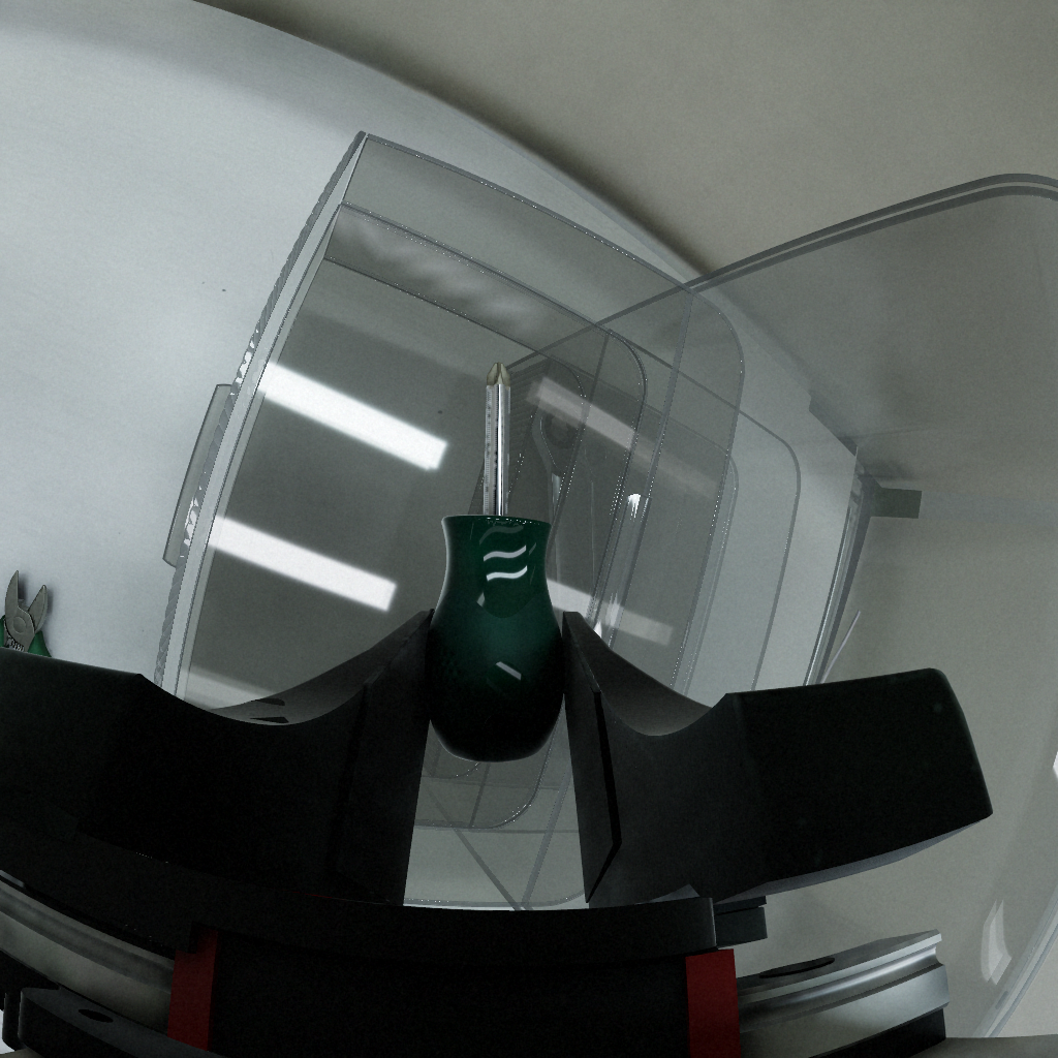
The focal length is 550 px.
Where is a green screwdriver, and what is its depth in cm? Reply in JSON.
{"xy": [490, 570], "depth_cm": 12.2}
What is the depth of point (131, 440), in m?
0.24
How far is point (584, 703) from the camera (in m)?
0.10
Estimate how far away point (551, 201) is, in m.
0.35
